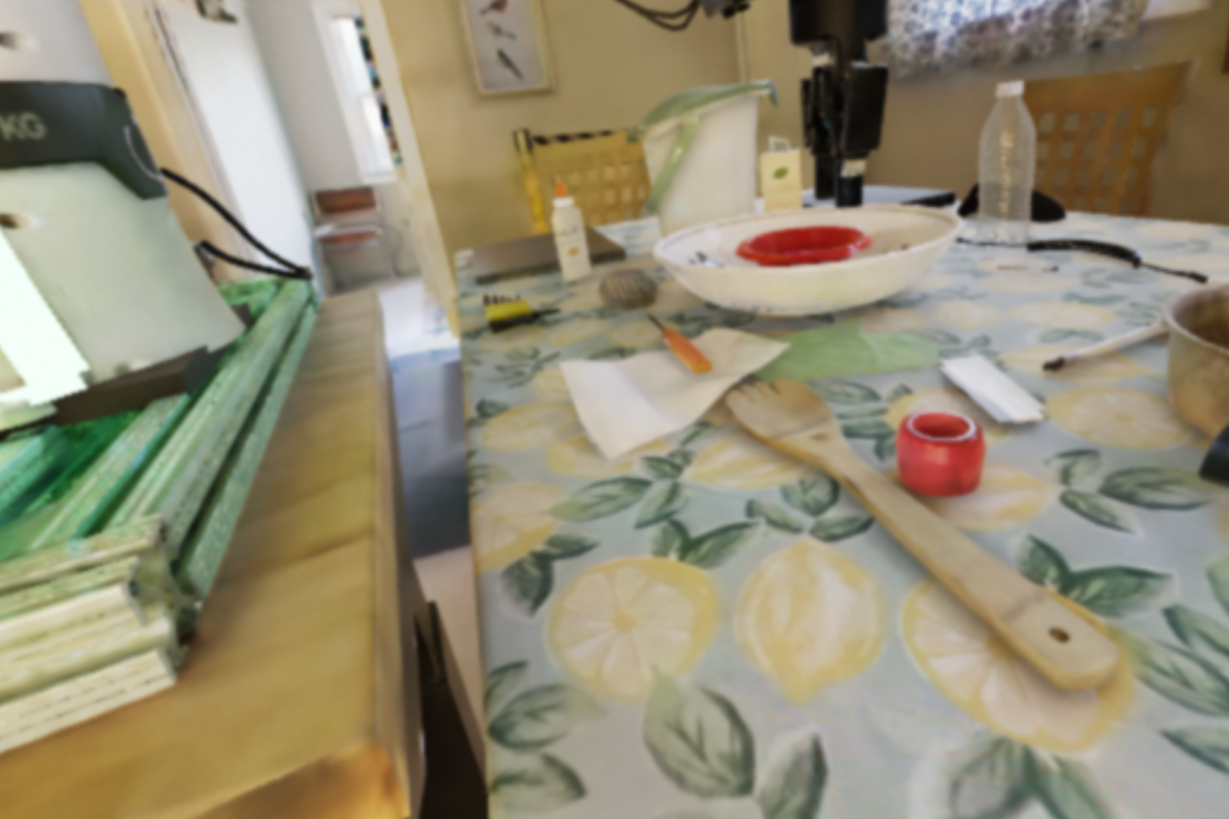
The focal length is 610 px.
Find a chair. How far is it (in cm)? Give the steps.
Pixel: (1051, 98)
Edge pixels: (1110, 71), (1124, 199)
Size in the image = √((1124 − 1110)² + (199 − 71)²) = 129 px
True size ≈ 30.1 cm
Depth = focal length × true size / size in the image = 610 × 30.1 / 129 = 142.3 cm
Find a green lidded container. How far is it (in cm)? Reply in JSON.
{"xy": [710, 136], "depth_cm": 83.6}
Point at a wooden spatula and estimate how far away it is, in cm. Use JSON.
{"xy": [1077, 658], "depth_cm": 21.0}
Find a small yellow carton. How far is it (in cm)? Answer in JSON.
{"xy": [780, 174], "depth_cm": 96.8}
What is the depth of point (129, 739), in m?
0.155
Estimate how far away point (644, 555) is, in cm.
30.3
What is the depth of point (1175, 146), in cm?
153.2
